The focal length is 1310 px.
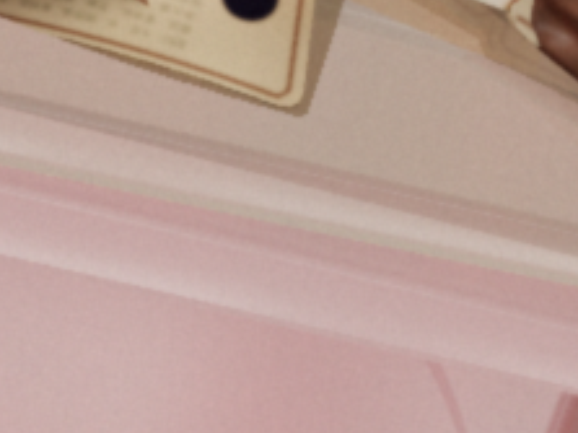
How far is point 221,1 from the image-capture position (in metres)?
0.224

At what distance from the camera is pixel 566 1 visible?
240 millimetres

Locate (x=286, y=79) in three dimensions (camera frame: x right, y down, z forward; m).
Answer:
(0.000, -0.023, 0.220)

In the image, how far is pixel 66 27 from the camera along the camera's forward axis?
0.215 m

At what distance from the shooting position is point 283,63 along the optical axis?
22.2 centimetres

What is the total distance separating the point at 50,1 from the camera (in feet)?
0.716

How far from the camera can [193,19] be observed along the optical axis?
8.70 inches

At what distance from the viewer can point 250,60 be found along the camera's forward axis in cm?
22.0

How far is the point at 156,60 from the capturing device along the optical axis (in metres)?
0.215

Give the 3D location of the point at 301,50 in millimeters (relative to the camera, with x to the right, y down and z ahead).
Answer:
(2, -28, 224)

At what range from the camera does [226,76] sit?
217 mm
